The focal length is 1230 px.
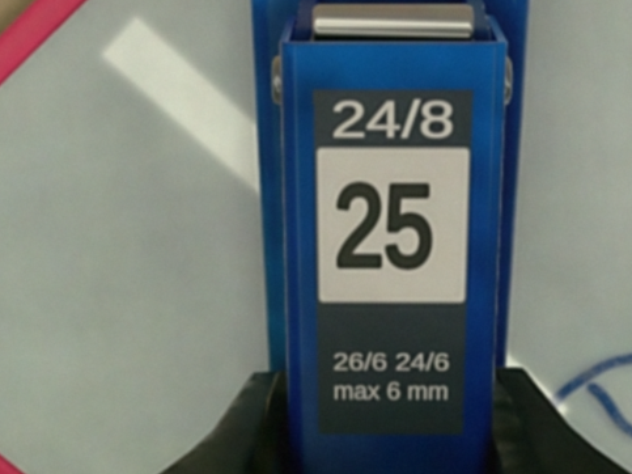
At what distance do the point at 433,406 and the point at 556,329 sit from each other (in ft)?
0.312

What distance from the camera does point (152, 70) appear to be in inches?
8.29

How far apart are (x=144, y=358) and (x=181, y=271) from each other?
0.020m

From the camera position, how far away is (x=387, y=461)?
0.143 m

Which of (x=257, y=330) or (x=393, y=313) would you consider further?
(x=257, y=330)

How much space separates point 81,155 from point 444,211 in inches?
4.01

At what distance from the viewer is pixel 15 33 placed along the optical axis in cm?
20.8

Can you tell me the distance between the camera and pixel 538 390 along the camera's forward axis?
157 mm

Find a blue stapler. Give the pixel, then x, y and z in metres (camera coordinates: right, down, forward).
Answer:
(395, 236), at (0.009, 0.000, 0.134)

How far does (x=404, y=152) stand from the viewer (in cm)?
13.1

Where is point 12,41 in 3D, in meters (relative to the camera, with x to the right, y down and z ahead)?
(-0.050, -0.033, 0.208)

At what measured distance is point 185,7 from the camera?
0.206 m

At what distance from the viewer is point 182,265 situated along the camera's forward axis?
226 mm

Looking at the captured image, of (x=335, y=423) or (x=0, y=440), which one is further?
(x=0, y=440)

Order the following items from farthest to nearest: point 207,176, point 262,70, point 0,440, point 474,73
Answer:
1. point 0,440
2. point 207,176
3. point 262,70
4. point 474,73

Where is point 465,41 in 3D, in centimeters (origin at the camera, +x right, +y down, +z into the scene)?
(1.6, -2.1, 13.1)

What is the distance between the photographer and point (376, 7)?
132 mm

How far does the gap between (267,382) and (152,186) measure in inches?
2.62
